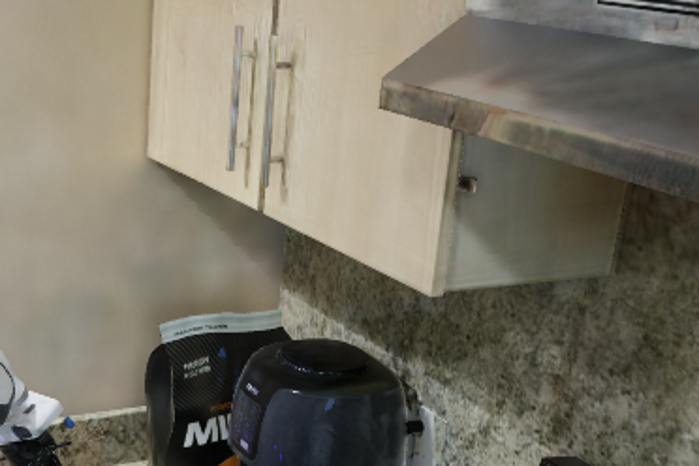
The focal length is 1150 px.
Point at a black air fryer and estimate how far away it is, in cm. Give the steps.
Position in the image: (314, 389)
Edge pixels: (235, 454), (405, 454)
Size in the image = 405 - 235 = 170 px
Actual size ~ 27.3 cm
Depth = focal length * actual size / size in the image = 1150 * 27.3 / 170 = 184.7 cm
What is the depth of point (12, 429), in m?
1.62
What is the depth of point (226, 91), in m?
1.74
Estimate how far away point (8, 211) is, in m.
1.95
